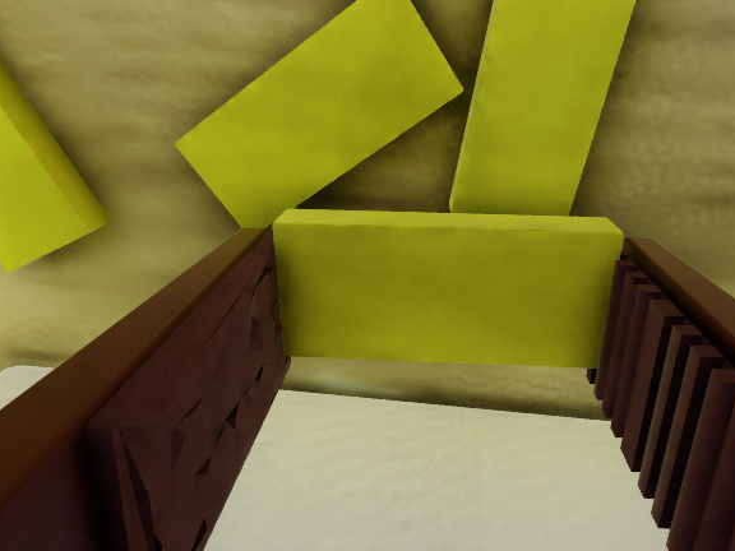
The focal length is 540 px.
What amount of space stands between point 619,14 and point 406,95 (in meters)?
0.034

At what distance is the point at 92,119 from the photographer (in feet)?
0.332

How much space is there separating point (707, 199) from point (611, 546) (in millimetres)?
62

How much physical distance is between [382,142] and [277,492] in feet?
0.199

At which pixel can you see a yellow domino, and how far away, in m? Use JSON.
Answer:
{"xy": [415, 273], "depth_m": 0.071}

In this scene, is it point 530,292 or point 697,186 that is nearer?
point 530,292

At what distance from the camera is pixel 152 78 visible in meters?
0.097

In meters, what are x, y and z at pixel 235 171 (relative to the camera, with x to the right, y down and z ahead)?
(-0.022, -0.018, 0.094)

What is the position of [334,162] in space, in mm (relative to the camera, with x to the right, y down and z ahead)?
(-5, -19, 91)

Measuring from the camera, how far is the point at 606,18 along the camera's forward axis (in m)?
0.078

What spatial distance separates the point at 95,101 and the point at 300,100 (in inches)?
1.56

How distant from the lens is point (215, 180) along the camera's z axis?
0.095m

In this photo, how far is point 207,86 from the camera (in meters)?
0.097

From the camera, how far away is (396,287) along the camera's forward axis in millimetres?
72

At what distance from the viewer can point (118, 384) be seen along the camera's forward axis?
4.2 centimetres

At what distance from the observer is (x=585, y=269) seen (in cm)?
6.8

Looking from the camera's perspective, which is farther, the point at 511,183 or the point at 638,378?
the point at 511,183
